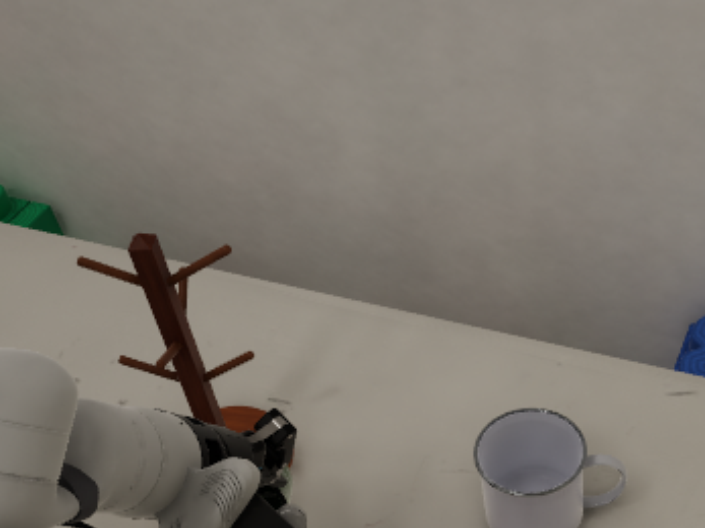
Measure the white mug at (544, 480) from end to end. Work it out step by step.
True size ≈ 13.3 cm
Opposite edges: (493, 419), (579, 523)
Size in pixels = √((579 - 493)² + (523 - 419)²) = 135 px
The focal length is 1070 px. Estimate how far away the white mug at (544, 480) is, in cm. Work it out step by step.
Distance = focal length × true size / size in pixels = 1070 × 13.3 / 135 = 105.4 cm
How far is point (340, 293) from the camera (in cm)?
160.9
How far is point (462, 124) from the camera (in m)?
1.295
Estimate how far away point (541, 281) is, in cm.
143.1
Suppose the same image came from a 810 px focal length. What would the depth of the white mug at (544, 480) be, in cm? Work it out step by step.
Distance = focal length × true size / size in pixels = 810 × 13.3 / 135 = 79.8 cm
